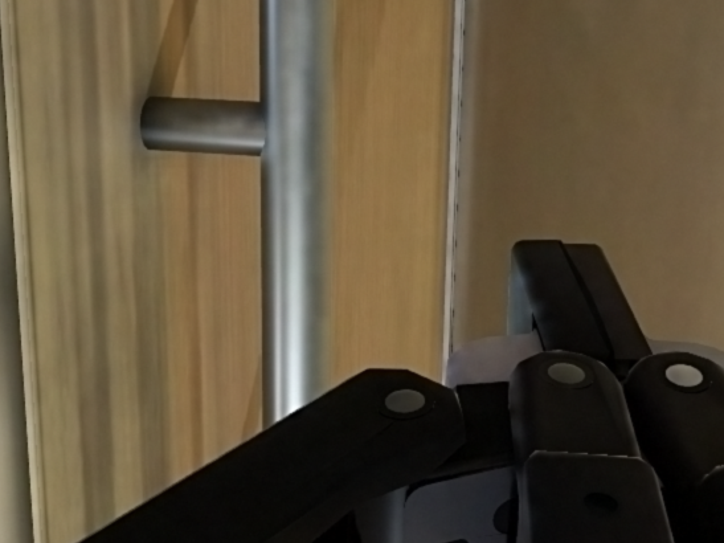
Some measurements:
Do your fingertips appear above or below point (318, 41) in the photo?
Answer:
below
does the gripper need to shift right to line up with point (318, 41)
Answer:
nope
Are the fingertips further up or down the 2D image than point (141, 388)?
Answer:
up
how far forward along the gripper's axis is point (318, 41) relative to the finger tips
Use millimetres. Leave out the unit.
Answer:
28
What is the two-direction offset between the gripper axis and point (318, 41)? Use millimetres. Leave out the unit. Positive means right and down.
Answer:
(-35, -31)
